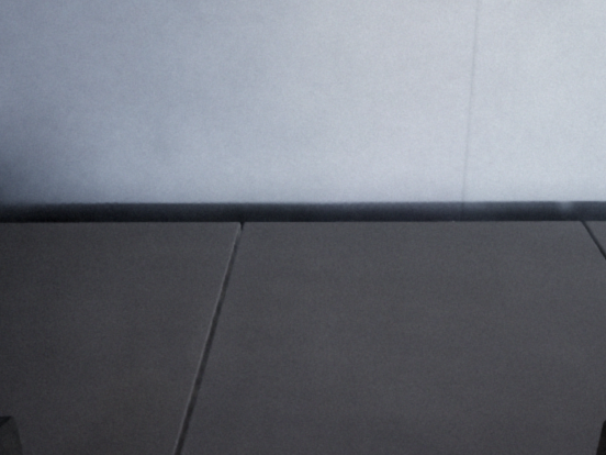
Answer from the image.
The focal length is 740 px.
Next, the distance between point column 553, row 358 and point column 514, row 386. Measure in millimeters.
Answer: About 63 mm apart.
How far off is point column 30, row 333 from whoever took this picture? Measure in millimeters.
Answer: 786 mm from the camera.
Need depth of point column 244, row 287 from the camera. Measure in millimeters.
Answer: Around 857 mm.
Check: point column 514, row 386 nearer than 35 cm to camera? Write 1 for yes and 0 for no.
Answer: 0
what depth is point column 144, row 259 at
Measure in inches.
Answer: Somewhere near 36.3 in.
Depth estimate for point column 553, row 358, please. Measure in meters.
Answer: The camera is 0.719 m from point column 553, row 358.
